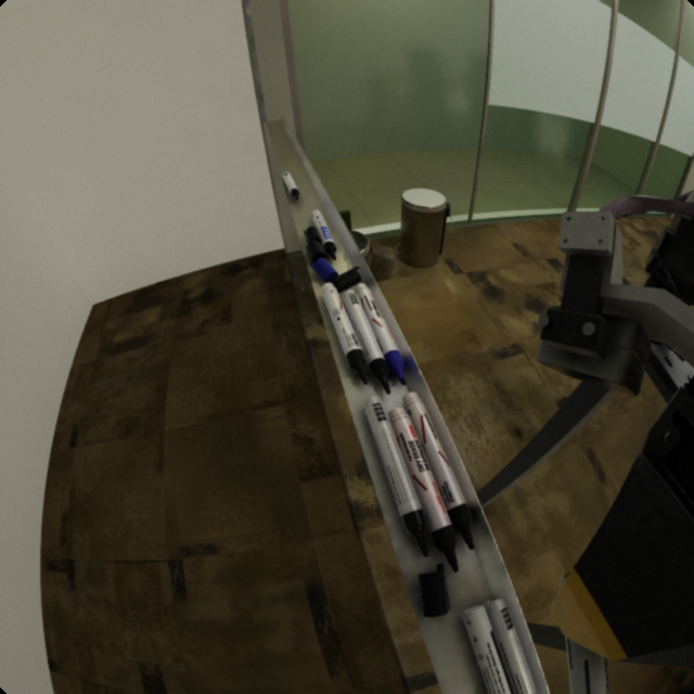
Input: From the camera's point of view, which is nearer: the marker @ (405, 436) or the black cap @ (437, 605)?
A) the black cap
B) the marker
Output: A
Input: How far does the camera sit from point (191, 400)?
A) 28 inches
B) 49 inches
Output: B
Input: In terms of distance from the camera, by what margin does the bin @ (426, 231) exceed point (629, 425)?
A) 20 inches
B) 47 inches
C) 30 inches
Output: A
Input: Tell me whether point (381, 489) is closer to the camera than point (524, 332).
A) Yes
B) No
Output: A
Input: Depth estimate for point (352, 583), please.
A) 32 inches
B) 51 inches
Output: A
